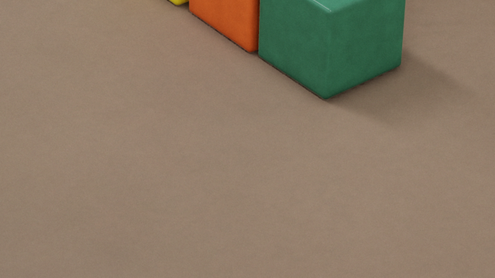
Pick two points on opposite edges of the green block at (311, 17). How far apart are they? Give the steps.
Actual size ≈ 6.8 cm
Endpoints: (259, 16), (404, 21)
Size in the image = √((404 − 259)² + (21 − 16)²) = 145 px
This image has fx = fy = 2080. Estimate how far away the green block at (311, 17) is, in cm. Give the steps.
Distance from the camera = focal length × actual size ÷ size in the image = 2080 × 6.8 ÷ 145 = 97.5 cm
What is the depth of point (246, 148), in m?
0.935
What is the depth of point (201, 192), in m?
0.905
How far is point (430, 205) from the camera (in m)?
0.901
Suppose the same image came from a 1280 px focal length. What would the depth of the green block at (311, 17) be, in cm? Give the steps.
Distance from the camera = focal length × actual size ÷ size in the image = 1280 × 6.8 ÷ 145 = 60.0 cm
